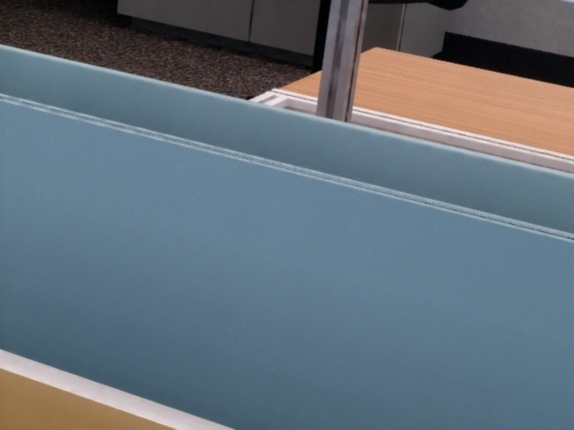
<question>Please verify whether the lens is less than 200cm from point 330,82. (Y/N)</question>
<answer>Y</answer>
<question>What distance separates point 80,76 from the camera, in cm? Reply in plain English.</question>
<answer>The camera sees point 80,76 at a depth of 36.2cm.</answer>
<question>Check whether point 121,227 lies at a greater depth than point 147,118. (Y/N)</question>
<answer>N</answer>
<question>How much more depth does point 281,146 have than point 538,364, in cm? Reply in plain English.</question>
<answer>Point 281,146 is farther from the camera than point 538,364 by 6.8cm.</answer>
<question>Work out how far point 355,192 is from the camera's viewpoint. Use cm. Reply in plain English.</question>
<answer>The distance from the camera to point 355,192 is 27.9cm.</answer>
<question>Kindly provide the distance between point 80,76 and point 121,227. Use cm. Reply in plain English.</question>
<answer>The real-world distance between point 80,76 and point 121,227 is approximately 7.3cm.</answer>
